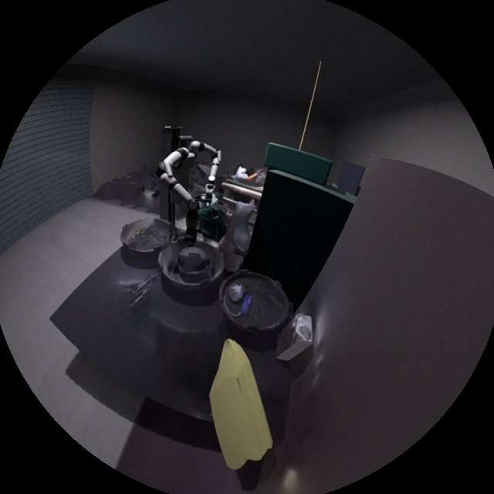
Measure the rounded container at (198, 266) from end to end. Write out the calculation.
Actual size ≈ 20.8 cm
Opposite edges: (177, 260), (210, 260)
Size in pixels = 210 - 177 = 33 px
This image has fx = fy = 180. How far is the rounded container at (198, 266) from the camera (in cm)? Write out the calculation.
Depth = focal length * actual size / size in pixels = 180 * 20.8 / 33 = 113.5 cm
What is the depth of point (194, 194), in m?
2.612
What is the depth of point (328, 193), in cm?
76.4
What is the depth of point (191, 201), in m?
0.890
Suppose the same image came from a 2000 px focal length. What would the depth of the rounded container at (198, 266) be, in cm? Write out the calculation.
Depth = focal length * actual size / size in pixels = 2000 * 20.8 / 33 = 1260.6 cm
